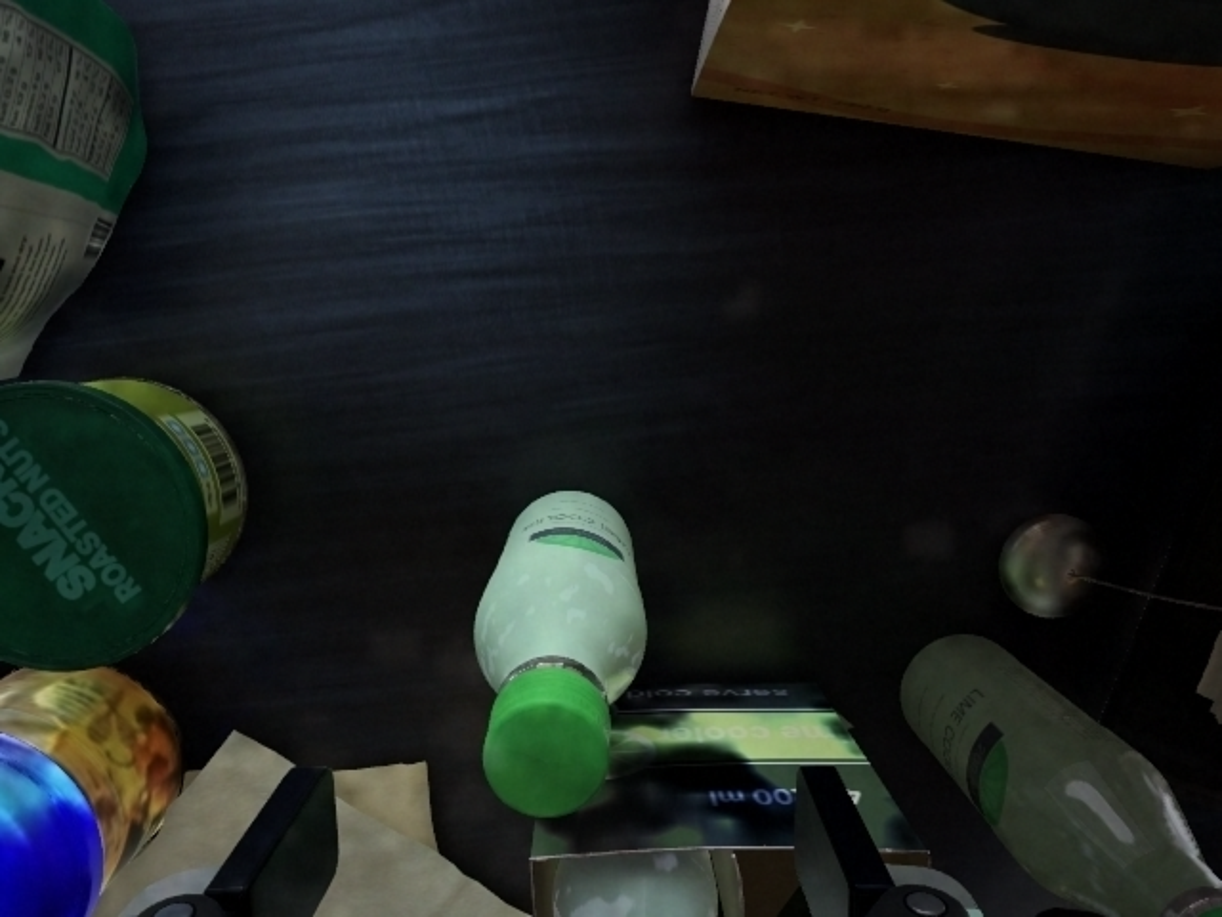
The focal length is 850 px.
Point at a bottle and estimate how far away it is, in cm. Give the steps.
Position in the image: (1014, 723)
Endpoints: (1004, 844), (1114, 733)
Span in the image = sqrt((1114 - 1004)^2 + (844 - 733)^2) = 156 px
Actual span ≈ 4.7 cm
Distance from the camera = focal length * actual span / span in the image = 850 * 4.7 / 156 = 25.6 cm
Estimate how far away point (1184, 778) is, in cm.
30.6
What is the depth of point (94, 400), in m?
0.250
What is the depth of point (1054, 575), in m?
0.312
